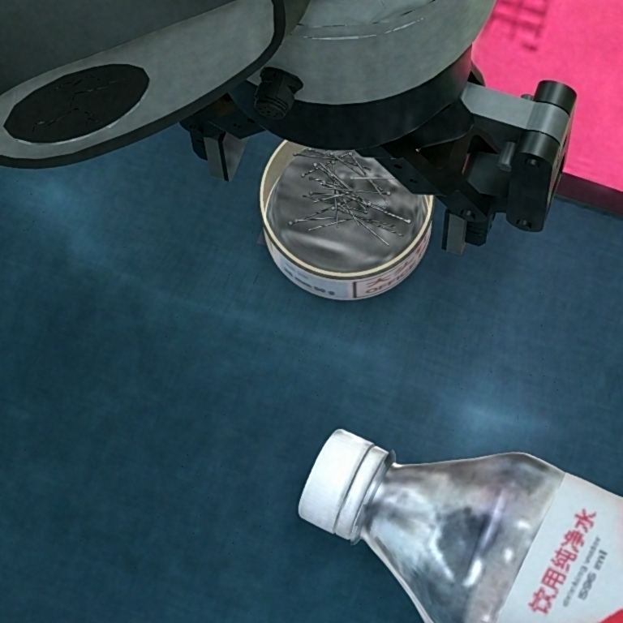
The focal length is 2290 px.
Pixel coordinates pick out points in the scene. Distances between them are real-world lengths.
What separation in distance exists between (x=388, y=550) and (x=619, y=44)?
8.34 inches

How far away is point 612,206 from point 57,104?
0.343m

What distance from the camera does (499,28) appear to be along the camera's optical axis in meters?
0.813

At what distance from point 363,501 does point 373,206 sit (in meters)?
0.106

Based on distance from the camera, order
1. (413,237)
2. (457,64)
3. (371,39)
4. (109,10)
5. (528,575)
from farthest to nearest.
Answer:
(413,237) > (528,575) > (457,64) > (371,39) > (109,10)

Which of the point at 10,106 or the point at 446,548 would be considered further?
the point at 446,548

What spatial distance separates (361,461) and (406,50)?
18.7cm

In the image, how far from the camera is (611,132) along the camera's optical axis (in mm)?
798

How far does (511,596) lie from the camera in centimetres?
69.0

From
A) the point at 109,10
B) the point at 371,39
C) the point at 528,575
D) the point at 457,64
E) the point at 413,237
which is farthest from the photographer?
the point at 413,237

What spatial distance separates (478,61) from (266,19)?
32.3cm

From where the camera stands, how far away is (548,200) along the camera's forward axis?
0.688 metres

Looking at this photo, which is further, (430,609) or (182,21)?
(430,609)

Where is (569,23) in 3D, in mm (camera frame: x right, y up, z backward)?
(91, 102, -812)

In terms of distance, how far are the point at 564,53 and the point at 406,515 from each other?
193mm

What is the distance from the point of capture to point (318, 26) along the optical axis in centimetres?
55.1

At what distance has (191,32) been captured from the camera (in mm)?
480

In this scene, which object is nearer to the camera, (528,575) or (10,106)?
(10,106)

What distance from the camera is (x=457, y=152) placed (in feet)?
2.284

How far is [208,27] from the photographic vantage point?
18.96 inches

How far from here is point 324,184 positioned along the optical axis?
0.764 m

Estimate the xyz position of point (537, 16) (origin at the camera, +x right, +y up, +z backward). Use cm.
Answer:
(8.0, 10.5, -81.4)

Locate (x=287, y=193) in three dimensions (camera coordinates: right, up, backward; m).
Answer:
(-0.008, 0.040, -0.774)
